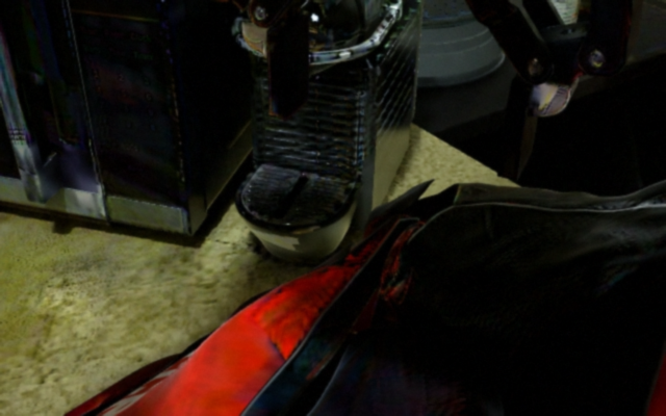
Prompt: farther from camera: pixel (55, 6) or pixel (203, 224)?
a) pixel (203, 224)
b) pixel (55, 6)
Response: a) pixel (203, 224)

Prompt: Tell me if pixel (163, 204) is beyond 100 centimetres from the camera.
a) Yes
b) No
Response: b) No

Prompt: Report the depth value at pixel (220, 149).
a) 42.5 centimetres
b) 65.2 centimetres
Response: b) 65.2 centimetres

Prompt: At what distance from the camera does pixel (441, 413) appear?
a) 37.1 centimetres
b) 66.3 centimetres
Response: a) 37.1 centimetres

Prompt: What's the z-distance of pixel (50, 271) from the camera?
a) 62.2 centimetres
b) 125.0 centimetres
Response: a) 62.2 centimetres

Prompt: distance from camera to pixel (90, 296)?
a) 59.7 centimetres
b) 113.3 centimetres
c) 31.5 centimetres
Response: a) 59.7 centimetres

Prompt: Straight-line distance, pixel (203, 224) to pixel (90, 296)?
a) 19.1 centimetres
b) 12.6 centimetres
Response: b) 12.6 centimetres

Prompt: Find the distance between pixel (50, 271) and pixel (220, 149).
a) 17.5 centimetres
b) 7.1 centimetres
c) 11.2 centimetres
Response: a) 17.5 centimetres

